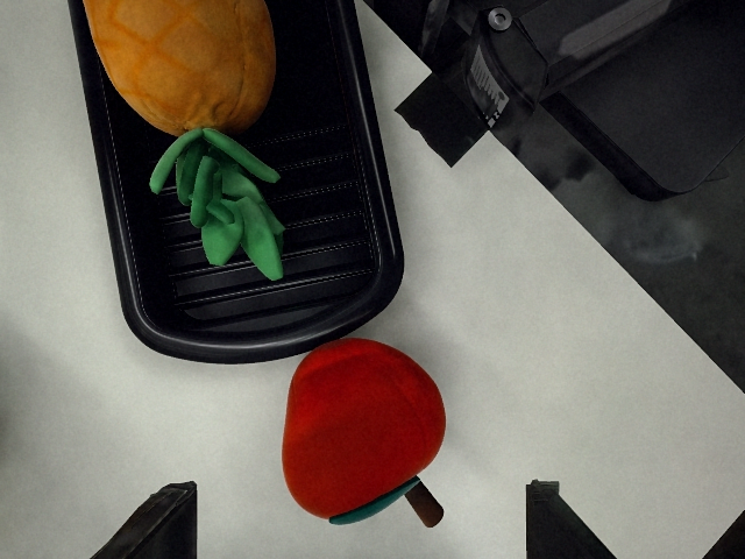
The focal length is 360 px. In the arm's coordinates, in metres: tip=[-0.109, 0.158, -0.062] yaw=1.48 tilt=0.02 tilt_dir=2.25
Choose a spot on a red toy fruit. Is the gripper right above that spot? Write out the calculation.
Red toy fruit: at (355, 405)
Where the gripper would land: (364, 445)
Error right in the image ≈ -0.003 m
Error up in the image ≈ 0.013 m
Image right, in the arm's axes = (cos(yaw), sin(yaw)) = (cos(1.48), sin(1.48)) = (0.091, 0.996)
Image up, in the arm's axes = (-sin(yaw), cos(yaw)) = (-0.996, 0.091)
Move = error right * image right + error up * image up = -0.003 * (0.091, 0.996) + 0.013 * (-0.996, 0.091) = (-0.013, -0.002) m
New position = tip + move = (-0.109, 0.158) + (-0.013, -0.002) = (-0.122, 0.156) m
Length of the move = sqrt((-0.013)^2 + (-0.002)^2) = 0.013 m
Lined up (within 0.02 m)? 0.013 < 0.02, so yes
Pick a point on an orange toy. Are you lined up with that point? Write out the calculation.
Orange toy: at (228, 54)
Where the gripper would land: (364, 445)
Error right in the image ≈ -0.061 m
Error up in the image ≈ 0.165 m
Image right, in the arm's axes = (cos(yaw), sin(yaw)) = (cos(1.48), sin(1.48)) = (0.091, 0.996)
Image up, in the arm's axes = (-sin(yaw), cos(yaw)) = (-0.996, 0.091)
Move = error right * image right + error up * image up = -0.061 * (0.091, 0.996) + 0.165 * (-0.996, 0.091) = (-0.170, -0.046) m
New position = tip + move = (-0.109, 0.158) + (-0.170, -0.046) = (-0.279, 0.112) m
Length of the move = sqrt((-0.170)^2 + (-0.046)^2) = 0.176 m
Lined up (within 0.02 m)? 0.176 >= 0.02, so no
